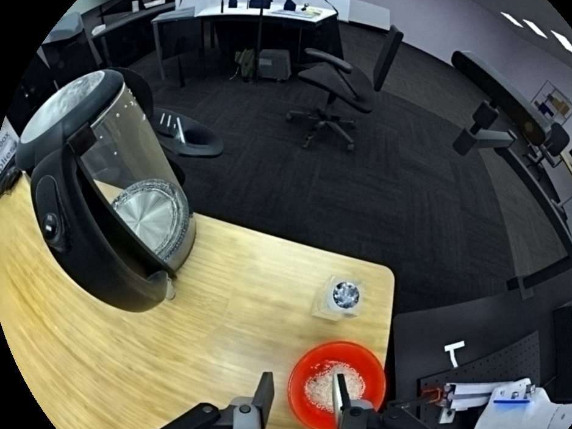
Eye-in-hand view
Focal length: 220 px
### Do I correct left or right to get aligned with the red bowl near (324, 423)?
I'm going with right.

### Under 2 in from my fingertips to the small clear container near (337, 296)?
No

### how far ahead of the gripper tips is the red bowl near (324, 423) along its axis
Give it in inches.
That'd be 2.4 in.

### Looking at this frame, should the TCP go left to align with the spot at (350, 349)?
No

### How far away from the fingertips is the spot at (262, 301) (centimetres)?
It measures 16.0 cm.

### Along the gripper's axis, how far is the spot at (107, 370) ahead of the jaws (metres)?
The spot at (107, 370): 0.051 m.

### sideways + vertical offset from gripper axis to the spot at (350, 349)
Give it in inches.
Go 2.0 in to the right and 1.1 in down.

